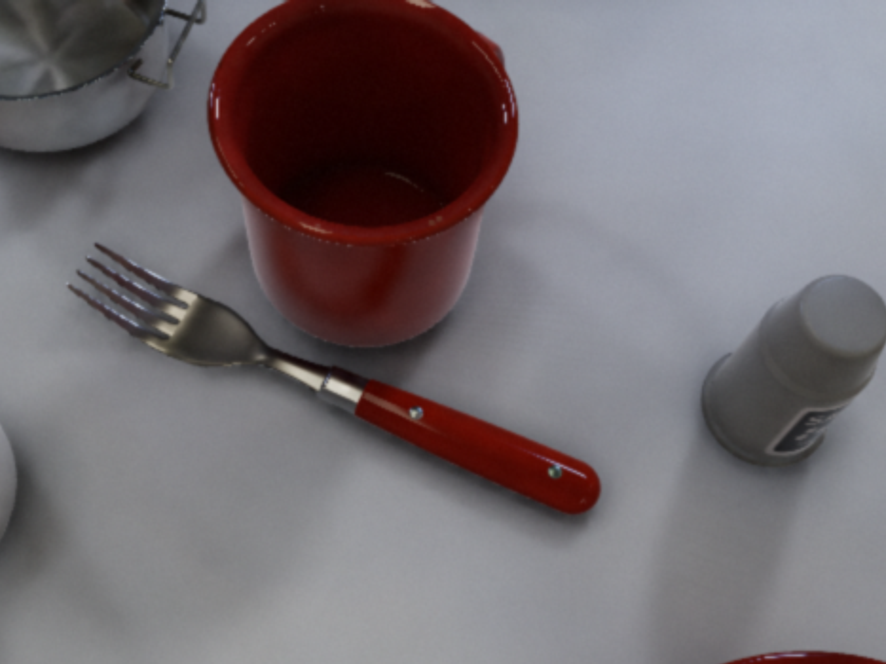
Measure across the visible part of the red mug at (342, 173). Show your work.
Actual size: about 8.0 cm
Edges: (226, 173), (506, 173)
Apparent size = 506 - 226 = 280 px
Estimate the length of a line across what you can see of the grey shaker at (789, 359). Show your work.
Actual size: about 3.8 cm
Edges: (755, 326), (842, 410)
Apparent size = sqrt((842 - 755)^2 + (410 - 326)^2) = 121 px
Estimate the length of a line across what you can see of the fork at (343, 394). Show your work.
Actual size: about 19.1 cm
Edges: (80, 276), (593, 506)
Apparent size = sqrt((593 - 80)^2 + (506 - 276)^2) = 562 px
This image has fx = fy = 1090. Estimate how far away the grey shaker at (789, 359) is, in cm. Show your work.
Depth = focal length * actual size / apparent size = 1090 * 3.8 / 121 = 34.2 cm
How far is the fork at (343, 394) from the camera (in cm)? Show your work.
Depth = focal length * actual size / apparent size = 1090 * 19.1 / 562 = 37.0 cm
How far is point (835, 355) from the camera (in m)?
0.319
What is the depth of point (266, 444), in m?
0.367
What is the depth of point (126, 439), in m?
0.363
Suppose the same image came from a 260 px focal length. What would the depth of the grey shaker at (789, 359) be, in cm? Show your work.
Depth = focal length * actual size / apparent size = 260 * 3.8 / 121 = 8.2 cm
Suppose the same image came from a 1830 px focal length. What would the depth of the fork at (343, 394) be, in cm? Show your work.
Depth = focal length * actual size / apparent size = 1830 * 19.1 / 562 = 62.2 cm
